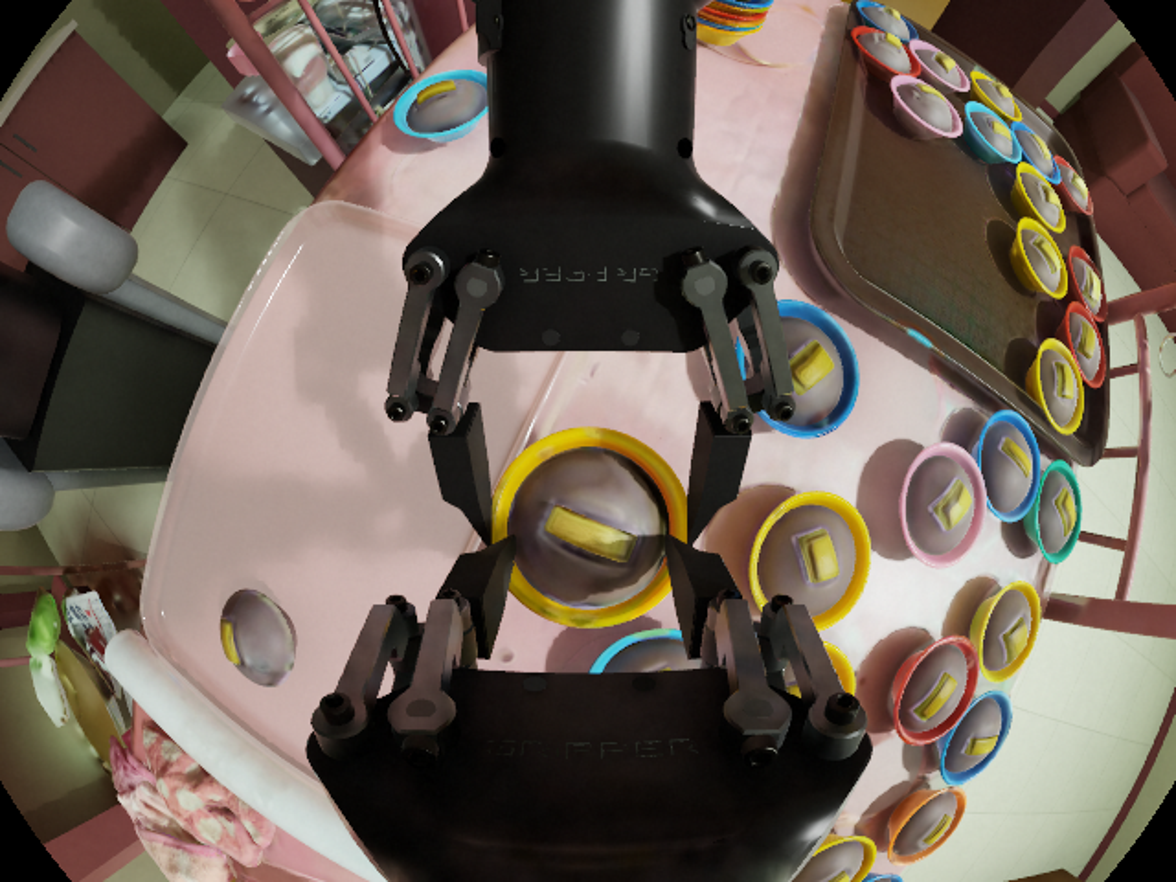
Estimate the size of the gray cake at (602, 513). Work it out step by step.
Actual size: about 6.2 cm
Opposite edges: (531, 585), (646, 470)
Apparent size = sqrt((646 - 531)^2 + (585 - 470)^2) = 163 px
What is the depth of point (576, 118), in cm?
7.5
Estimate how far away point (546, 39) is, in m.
0.066
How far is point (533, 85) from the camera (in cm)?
7.2
